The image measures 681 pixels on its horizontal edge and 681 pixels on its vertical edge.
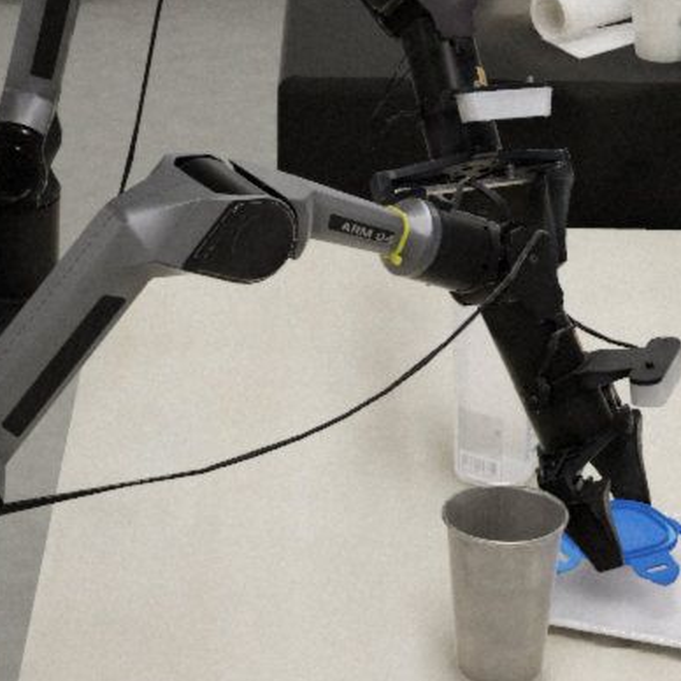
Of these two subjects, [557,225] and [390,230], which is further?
[557,225]

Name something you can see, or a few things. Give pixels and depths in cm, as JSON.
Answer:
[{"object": "blue lid", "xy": [639, 534], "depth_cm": 235.5}, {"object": "tissue roll", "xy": [573, 14], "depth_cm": 308.6}, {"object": "silver metal cup", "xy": [497, 585], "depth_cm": 218.7}]

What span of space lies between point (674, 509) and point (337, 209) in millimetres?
462

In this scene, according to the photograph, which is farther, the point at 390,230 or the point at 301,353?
the point at 301,353

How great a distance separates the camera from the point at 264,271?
211.4 centimetres

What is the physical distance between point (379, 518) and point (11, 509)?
45.4cm

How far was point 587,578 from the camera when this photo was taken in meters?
2.370

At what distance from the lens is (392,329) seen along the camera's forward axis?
108.77 inches

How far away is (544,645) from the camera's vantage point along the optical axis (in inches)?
88.17

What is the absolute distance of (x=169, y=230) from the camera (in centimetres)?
208.5

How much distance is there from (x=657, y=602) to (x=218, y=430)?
43.0 centimetres

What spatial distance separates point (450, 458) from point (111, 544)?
301 mm

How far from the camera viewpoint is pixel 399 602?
2339 millimetres

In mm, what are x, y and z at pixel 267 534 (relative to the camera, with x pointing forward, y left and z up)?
(2429, 56, -149)

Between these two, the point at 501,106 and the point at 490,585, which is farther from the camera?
the point at 501,106

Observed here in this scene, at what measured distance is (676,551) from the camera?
240.8cm

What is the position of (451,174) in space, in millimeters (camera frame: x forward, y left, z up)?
(2498, -88, 131)

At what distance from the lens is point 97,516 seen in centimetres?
245.1
